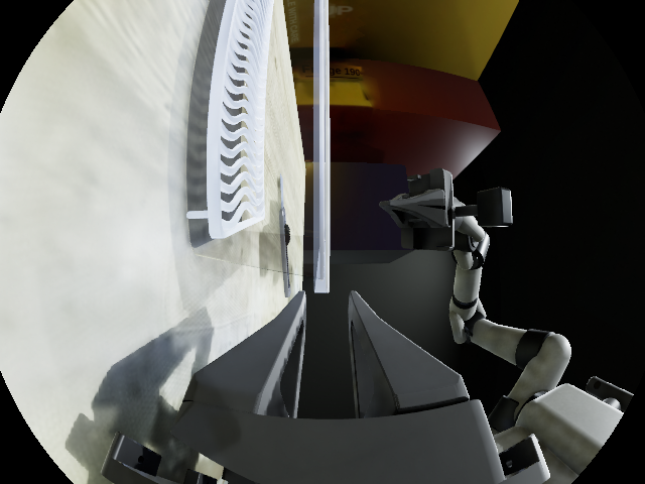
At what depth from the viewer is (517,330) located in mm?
371

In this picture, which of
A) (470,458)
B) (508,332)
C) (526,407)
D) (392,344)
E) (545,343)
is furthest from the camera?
(508,332)

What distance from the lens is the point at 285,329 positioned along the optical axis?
7.5cm

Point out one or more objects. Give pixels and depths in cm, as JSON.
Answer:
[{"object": "translucent plastic lid", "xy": [324, 15], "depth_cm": 7.0}]

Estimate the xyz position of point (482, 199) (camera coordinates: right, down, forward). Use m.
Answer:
(0.183, -0.049, 0.229)

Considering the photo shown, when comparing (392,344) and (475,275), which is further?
(475,275)

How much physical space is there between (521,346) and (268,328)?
511mm

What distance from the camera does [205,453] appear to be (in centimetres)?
3.1

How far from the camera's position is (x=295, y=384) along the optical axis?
0.292ft

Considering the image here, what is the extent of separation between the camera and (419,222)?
0.277 metres

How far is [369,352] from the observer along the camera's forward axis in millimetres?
67

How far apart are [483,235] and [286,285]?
0.326 metres

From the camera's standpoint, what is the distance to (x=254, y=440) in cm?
3.5

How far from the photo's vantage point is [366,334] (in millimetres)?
72

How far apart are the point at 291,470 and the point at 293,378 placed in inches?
2.46

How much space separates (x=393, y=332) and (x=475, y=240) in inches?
13.01

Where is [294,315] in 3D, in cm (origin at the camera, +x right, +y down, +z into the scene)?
(-1.0, 2.7, 8.6)

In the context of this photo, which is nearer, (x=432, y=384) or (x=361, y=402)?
(x=432, y=384)
